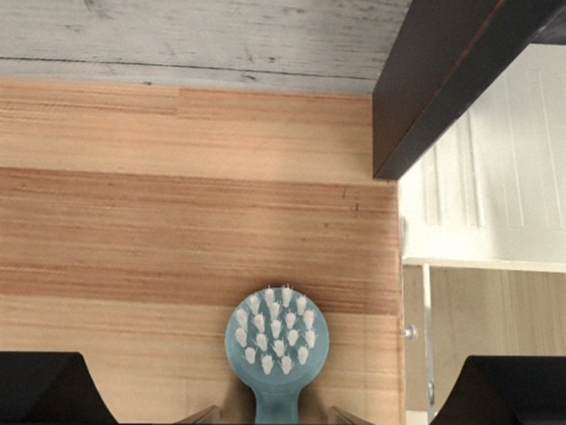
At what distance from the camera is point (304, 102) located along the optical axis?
0.614ft

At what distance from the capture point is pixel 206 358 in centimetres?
15.6

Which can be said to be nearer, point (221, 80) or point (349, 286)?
point (349, 286)

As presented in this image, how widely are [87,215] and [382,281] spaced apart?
143 mm

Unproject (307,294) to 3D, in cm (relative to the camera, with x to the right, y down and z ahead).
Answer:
(1.1, 3.7, 16.3)

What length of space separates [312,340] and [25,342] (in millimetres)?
127

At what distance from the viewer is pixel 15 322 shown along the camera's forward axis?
160 millimetres

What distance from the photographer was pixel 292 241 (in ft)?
0.555

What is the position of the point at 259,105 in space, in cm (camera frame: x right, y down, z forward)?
(-1.2, -5.6, 18.7)

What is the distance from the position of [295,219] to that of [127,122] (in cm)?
10.0

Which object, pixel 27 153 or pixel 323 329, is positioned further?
pixel 27 153

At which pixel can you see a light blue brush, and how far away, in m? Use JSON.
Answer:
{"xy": [282, 321], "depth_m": 0.148}

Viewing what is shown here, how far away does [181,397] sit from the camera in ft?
0.501

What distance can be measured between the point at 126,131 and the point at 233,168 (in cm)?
5.8

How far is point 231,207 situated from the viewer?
173 mm

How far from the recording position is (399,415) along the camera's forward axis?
15.1 centimetres

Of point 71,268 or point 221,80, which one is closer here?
point 71,268

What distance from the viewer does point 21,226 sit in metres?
0.170
